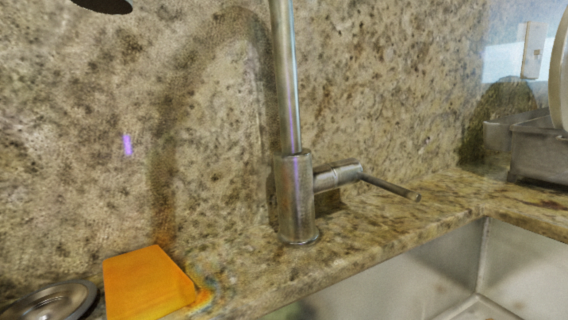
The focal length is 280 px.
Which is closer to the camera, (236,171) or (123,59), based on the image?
(123,59)

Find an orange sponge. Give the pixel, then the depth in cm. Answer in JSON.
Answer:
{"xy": [136, 285], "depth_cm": 25.1}

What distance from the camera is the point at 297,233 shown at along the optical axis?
322 mm

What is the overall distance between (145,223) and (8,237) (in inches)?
4.51

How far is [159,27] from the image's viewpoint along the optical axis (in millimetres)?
283

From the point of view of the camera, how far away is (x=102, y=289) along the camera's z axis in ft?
0.916

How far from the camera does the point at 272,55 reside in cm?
34.0

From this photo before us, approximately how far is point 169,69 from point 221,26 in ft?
0.243

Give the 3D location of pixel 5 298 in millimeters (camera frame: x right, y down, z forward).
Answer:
(-268, 133, 272)

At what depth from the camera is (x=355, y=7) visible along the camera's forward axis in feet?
1.235

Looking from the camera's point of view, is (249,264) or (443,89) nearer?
(249,264)

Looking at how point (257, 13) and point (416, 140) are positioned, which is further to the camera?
point (416, 140)

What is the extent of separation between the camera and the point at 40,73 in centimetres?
25.1

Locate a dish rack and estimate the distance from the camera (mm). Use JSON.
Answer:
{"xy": [527, 134], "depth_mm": 415}

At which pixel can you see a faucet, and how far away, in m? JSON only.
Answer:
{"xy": [301, 204], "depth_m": 0.313}

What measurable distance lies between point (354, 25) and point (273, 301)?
35.2 cm

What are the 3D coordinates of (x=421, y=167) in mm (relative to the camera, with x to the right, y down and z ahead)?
(248, 13, 503)

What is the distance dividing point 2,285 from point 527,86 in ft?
2.980

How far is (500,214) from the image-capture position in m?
0.374

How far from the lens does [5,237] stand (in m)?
0.263
